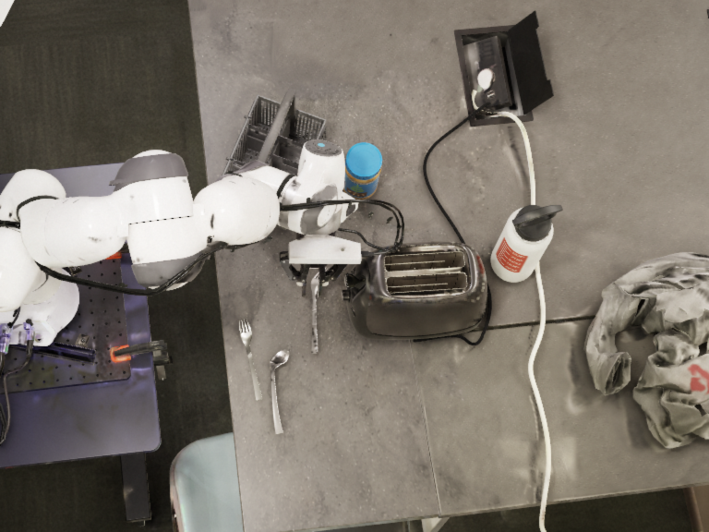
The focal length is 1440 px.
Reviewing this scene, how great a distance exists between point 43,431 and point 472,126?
1072 millimetres

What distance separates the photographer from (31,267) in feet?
7.89

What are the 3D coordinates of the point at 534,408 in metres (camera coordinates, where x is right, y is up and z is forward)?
(0.354, -0.281, 2.828)

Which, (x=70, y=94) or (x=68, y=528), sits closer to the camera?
(x=68, y=528)

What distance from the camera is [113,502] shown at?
11.999 feet

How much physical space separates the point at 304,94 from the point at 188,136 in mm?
1054

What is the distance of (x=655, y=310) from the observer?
9.351 feet

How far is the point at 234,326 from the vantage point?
283.5 cm

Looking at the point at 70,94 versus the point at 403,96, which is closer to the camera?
the point at 403,96

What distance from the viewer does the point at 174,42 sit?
4090mm

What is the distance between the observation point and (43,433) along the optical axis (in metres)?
2.73

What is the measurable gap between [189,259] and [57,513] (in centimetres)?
162.3

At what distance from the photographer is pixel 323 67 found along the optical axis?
303.2 centimetres

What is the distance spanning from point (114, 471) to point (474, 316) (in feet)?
4.30

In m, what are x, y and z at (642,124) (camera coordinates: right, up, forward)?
(0.612, 0.300, 3.043)

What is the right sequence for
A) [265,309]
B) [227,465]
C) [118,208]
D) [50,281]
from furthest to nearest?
[227,465] → [265,309] → [50,281] → [118,208]

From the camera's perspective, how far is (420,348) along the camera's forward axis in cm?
285.2
